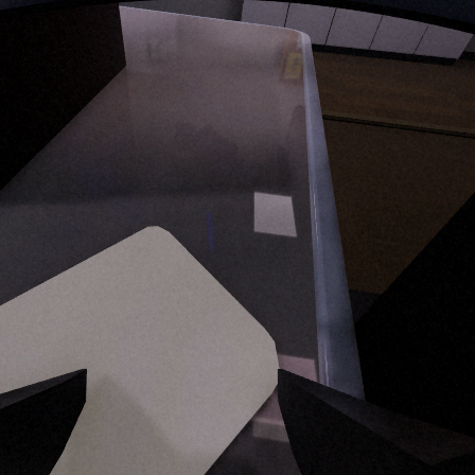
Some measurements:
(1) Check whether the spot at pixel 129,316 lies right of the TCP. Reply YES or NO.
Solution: NO
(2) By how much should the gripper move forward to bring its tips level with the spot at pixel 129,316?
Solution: 20 millimetres
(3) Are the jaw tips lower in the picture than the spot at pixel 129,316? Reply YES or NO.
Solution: YES
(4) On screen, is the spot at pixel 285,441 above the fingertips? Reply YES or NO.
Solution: NO
